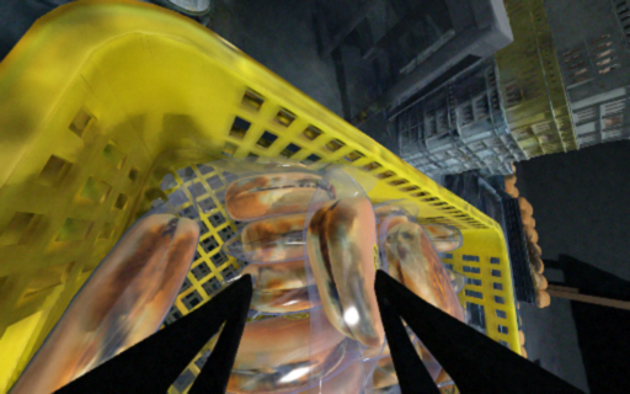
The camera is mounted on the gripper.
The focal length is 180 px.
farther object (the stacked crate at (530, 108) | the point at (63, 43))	The stacked crate at (530, 108).
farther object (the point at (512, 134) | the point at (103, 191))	The point at (512, 134).
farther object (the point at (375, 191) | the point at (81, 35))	The point at (375, 191).
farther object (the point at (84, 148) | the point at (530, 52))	The point at (530, 52).
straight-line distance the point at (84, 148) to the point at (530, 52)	1125 mm.
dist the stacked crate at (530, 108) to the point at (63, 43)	1005 mm.
